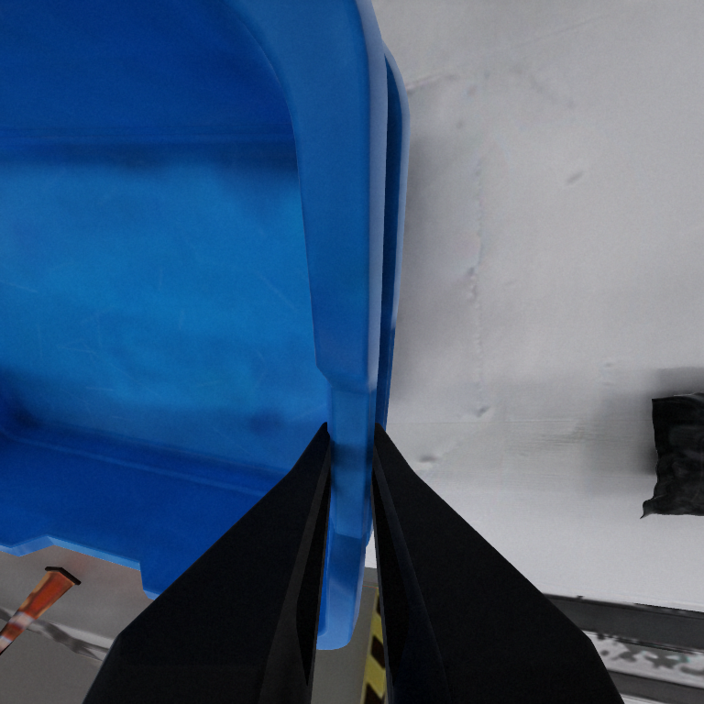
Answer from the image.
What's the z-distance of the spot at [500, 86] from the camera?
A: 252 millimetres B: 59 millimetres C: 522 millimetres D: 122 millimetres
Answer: D
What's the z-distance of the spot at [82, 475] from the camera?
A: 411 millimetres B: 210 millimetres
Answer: B
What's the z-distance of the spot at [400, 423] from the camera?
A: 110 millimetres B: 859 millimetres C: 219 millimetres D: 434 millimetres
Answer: C
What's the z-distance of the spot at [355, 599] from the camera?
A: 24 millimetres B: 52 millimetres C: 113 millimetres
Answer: C
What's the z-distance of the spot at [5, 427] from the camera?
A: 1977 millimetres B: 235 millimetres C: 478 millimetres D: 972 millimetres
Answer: B
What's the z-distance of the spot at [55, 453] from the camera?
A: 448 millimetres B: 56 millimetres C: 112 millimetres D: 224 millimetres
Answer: D
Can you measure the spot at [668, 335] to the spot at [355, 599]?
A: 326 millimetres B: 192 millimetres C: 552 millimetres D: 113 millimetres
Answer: B
